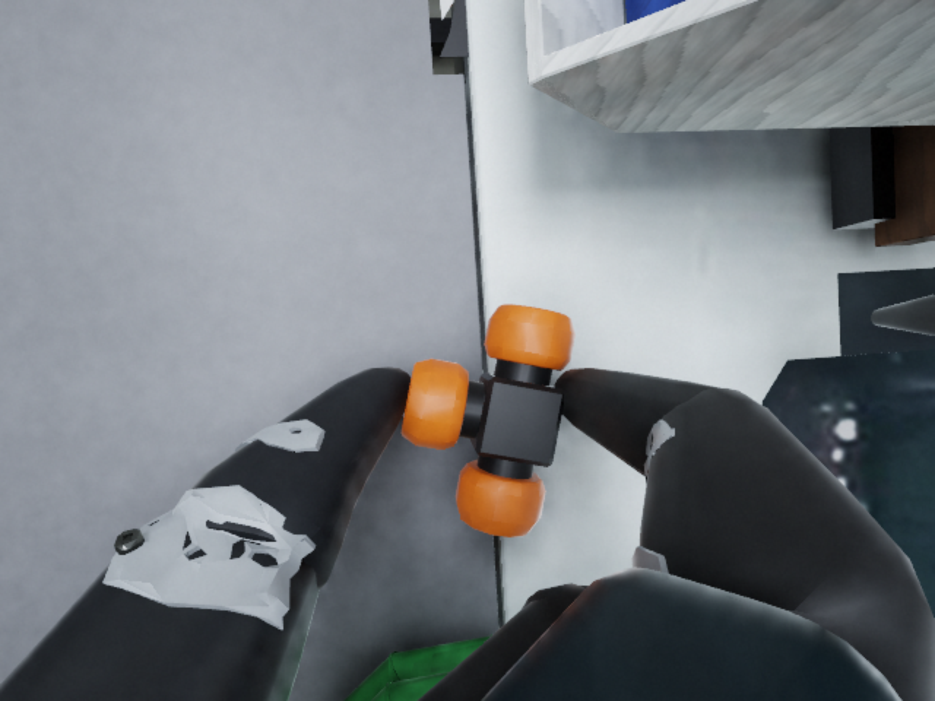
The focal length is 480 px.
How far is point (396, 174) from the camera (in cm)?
12.3
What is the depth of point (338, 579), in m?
0.124
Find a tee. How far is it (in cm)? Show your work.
Location: (514, 438)
Opposite edges: (462, 521), (504, 304)
Apparent size = sqrt((504 - 462)^2 + (521 - 304)^2) = 221 px
Real size: about 4.5 cm
Depth = focal length * real size / apparent size = 480 * 4.5 / 221 = 9.8 cm
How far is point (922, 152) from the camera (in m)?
0.112
